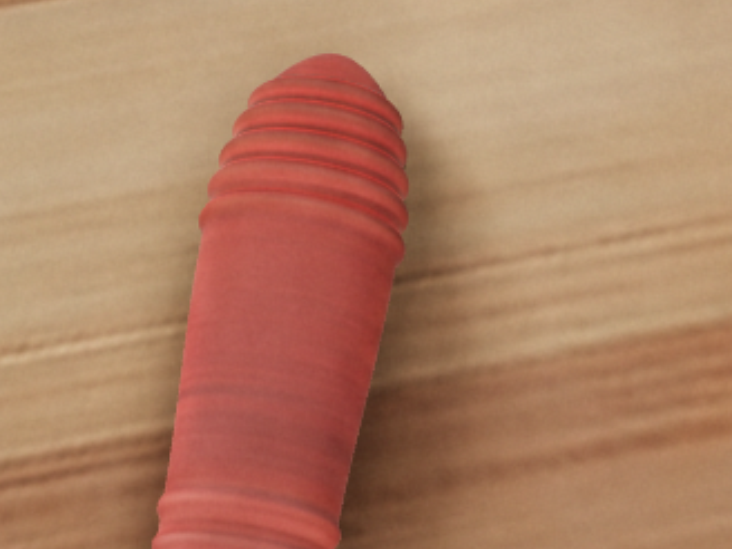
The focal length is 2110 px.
Give me the depth of the red-handled utensil seen at (266, 532).
1: 9 cm
2: 21 cm
3: 14 cm
4: 32 cm
Answer:
2
Work out how far the surface at (94, 367) is from the surface at (88, 23).
1: 3 cm
2: 5 cm
3: 7 cm
Answer:
2
Would you say the surface at (88, 23) or the surface at (342, 480) is farther from the camera?
1: the surface at (342, 480)
2: the surface at (88, 23)
Answer:
2
